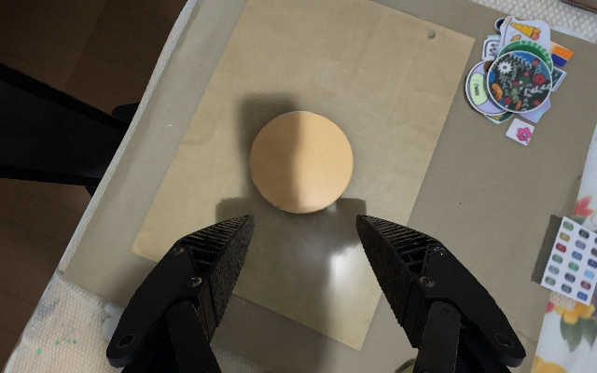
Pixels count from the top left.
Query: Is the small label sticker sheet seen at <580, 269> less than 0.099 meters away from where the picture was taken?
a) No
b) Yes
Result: a
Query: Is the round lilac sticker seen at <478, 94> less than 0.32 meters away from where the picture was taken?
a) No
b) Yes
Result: b
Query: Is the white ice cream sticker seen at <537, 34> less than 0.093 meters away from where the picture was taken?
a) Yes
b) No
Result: b
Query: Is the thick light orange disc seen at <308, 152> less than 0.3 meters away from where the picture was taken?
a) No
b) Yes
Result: b
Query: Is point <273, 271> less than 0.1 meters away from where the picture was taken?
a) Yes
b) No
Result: b
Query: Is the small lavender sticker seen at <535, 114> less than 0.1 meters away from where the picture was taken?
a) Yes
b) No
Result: b
